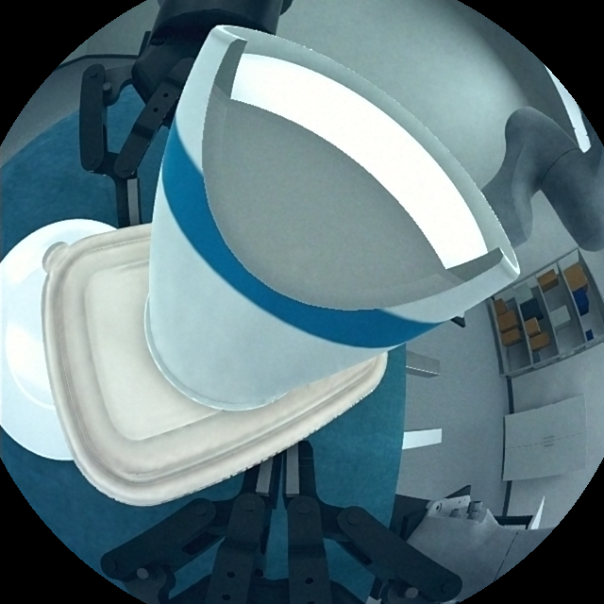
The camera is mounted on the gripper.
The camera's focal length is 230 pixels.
- Tell me: the spot at (447,506) or the spot at (324,534), which is nearer the camera?
[A] the spot at (324,534)
[B] the spot at (447,506)
- A
- Which sits in front relative to the camera, the spot at (457,303) or the white paper cup at pixel (321,182)?
[A] the white paper cup at pixel (321,182)
[B] the spot at (457,303)
- B
- What's the distance from my viewpoint to the spot at (126,176)?
[A] 0.079 m
[B] 0.212 m
[C] 0.129 m
- A
- Compute the depth of the spot at (310,472) in camera coordinates.
[A] 0.083 m
[B] 0.044 m
- A
- Say the depth of the spot at (122,320).
[A] 0.068 m
[B] 0.145 m
[C] 0.032 m
[D] 0.015 m
- A
- Compute the depth of the spot at (220,464) in camera coordinates.
[A] 0.324 m
[B] 0.071 m
[C] 0.152 m
[D] 0.033 m
- B
- What's the 3D distance the white paper cup at pixel (321,182) to the spot at (126,176)?
[A] 0.046 m
[B] 0.198 m
[C] 0.095 m
[D] 0.022 m
- C
- What's the distance between the spot at (457,303) and the spot at (220,464)?
[A] 0.141 m
[B] 0.210 m
[C] 0.063 m
[D] 0.094 m
- D
